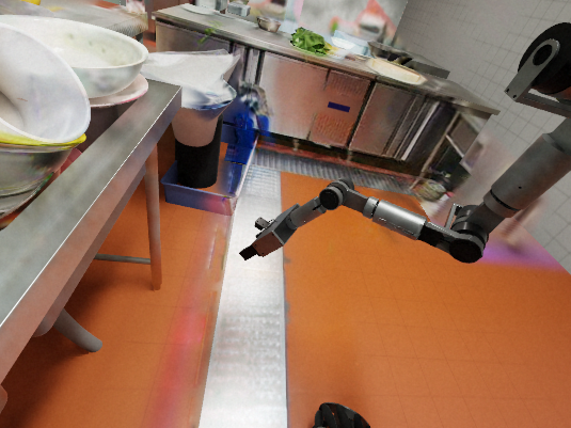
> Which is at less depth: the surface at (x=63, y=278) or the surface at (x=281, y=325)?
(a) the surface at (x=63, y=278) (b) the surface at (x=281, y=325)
a
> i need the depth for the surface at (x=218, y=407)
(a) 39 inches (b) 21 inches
a
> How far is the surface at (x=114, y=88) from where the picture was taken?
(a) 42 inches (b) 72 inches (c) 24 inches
c
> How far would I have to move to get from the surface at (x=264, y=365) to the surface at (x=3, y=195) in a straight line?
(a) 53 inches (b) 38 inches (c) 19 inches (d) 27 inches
b
